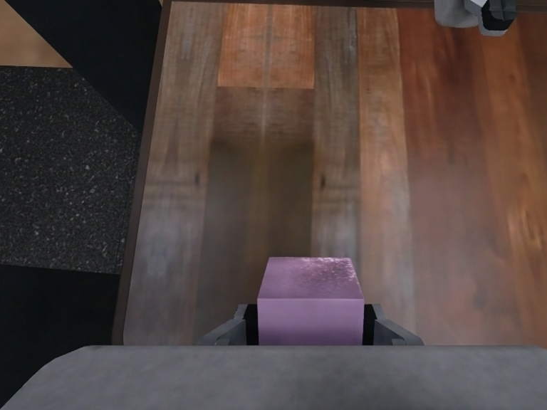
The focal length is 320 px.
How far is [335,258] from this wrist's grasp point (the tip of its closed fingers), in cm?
3.5

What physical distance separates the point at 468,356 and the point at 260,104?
0.313 m

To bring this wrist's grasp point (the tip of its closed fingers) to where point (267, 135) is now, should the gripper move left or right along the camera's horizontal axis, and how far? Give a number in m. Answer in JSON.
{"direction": "left", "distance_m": 0.026}

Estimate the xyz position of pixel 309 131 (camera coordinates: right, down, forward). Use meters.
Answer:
(0.041, -0.081, 0.350)

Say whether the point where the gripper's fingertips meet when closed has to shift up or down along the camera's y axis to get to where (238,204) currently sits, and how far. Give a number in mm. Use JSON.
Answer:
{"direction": "up", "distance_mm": 62}

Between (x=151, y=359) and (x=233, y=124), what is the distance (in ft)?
0.904

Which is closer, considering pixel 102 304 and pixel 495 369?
pixel 495 369

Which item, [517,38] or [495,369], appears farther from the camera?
[517,38]

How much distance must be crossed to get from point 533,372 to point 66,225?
4.003 feet

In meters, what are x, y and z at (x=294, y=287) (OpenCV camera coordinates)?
(0.011, 0.040, 0.156)

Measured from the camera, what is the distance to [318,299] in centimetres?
14.5

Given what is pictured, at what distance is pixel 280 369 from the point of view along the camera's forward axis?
4.54 inches

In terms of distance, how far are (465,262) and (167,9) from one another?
0.445m

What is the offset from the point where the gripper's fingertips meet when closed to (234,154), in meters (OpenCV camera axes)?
(-0.061, -0.115, 0.169)

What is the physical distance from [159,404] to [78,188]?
1.170 metres

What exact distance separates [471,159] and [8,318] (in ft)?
1.600

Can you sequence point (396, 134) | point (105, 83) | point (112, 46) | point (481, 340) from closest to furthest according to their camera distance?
1. point (481, 340)
2. point (396, 134)
3. point (112, 46)
4. point (105, 83)

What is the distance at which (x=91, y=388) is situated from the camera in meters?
0.114

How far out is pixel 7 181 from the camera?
113.8 centimetres

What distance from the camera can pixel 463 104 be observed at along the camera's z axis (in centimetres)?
34.3

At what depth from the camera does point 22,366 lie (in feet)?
1.148

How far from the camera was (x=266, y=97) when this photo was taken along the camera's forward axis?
36.5 cm

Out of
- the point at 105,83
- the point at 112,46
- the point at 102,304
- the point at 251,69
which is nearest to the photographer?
the point at 251,69

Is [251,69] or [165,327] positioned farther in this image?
[251,69]

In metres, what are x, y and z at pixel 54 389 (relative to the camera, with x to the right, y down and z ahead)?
(-0.072, 0.061, 0.115)

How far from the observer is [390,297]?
29.8cm

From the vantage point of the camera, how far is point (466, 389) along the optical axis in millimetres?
100
